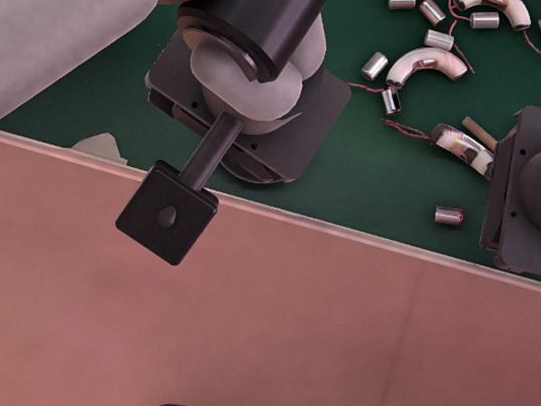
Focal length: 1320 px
The z-distance from the camera to the white curved tube seen at x=457, y=67 is 0.93 m.
As the crow flies, the point at x=29, y=337 to the point at x=503, y=107 is 0.86 m.
The long wooden stick seen at x=479, y=135 appears at a camera distance of 0.93 m.
